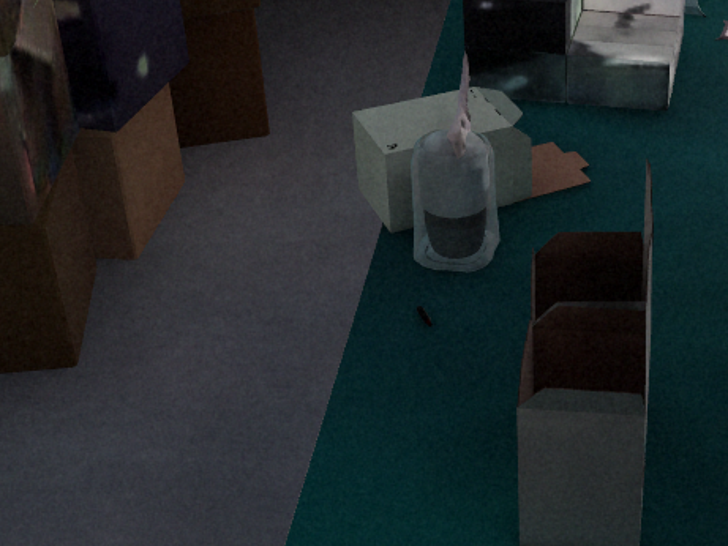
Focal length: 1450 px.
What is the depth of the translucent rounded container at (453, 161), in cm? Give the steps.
Real size ≈ 13.1 cm
Endpoints: (410, 163), (494, 160)
Apparent size = √((494 − 410)² + (163 − 160)²) = 84 px
Depth = focal length × real size ÷ apparent size = 1450 × 13.1 ÷ 84 = 226.1 cm
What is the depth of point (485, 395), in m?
2.097
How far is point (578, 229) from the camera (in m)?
2.470
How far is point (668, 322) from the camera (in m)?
2.250
